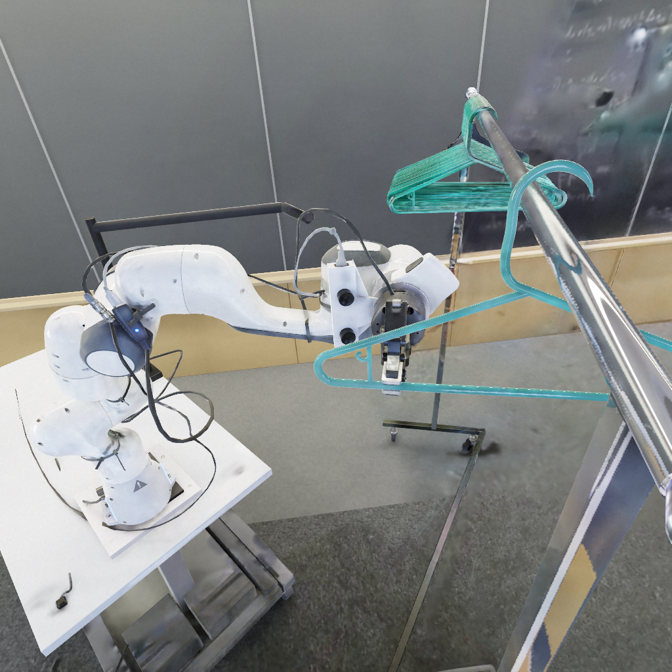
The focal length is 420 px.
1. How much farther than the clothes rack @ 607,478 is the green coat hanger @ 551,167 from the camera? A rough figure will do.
Approx. 0.1 meters.
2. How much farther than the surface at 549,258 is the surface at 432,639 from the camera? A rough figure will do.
Approx. 1.2 meters.
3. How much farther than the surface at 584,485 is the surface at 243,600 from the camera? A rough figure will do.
Approx. 1.2 meters.
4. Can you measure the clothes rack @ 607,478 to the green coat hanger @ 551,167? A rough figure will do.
Approx. 0.2 meters.
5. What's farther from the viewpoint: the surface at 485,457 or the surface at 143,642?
The surface at 485,457.
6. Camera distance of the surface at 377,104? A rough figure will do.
Approx. 2.0 meters.
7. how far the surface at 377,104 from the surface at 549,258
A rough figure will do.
Approx. 2.0 meters.
